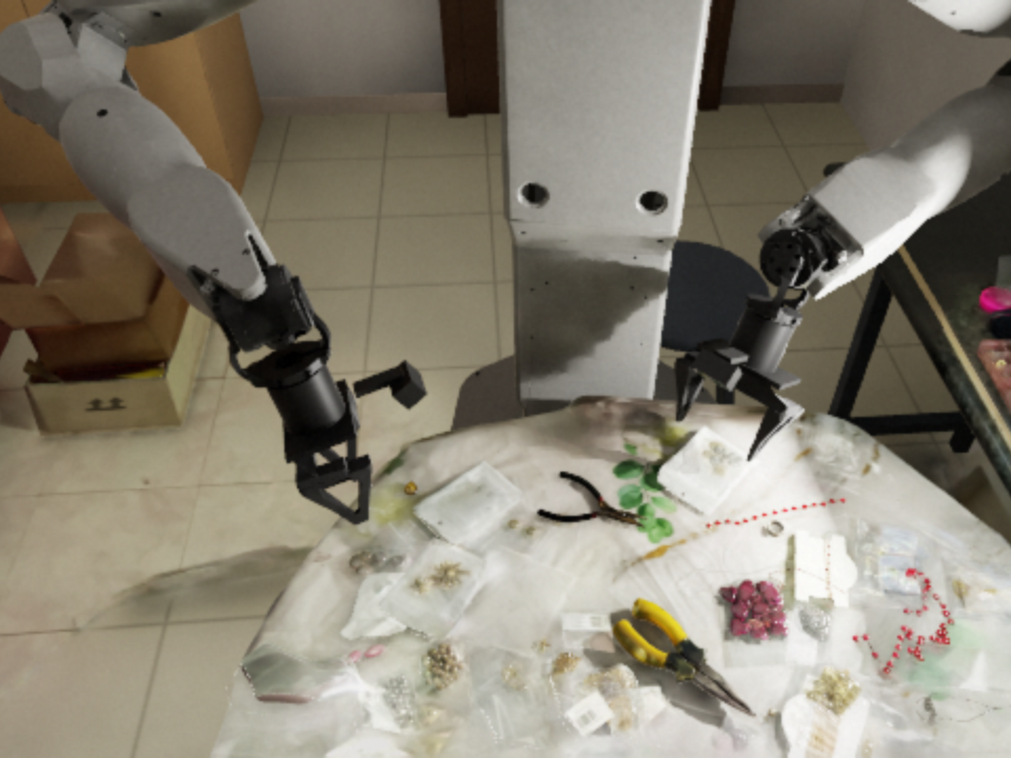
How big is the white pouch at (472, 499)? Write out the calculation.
True size ≈ 10.4 cm
Edge pixels: (430, 528), (505, 478)
Size in the image = √((505 − 430)² + (528 − 478)²) = 90 px
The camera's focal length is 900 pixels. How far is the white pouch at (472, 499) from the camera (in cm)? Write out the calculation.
Depth = focal length × true size ÷ size in the image = 900 × 10.4 ÷ 90 = 104.0 cm
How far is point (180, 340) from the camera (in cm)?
206.0
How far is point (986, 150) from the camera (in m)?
0.96
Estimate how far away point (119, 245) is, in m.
2.07
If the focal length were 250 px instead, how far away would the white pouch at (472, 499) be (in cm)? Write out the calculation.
Depth = focal length × true size ÷ size in the image = 250 × 10.4 ÷ 90 = 28.9 cm
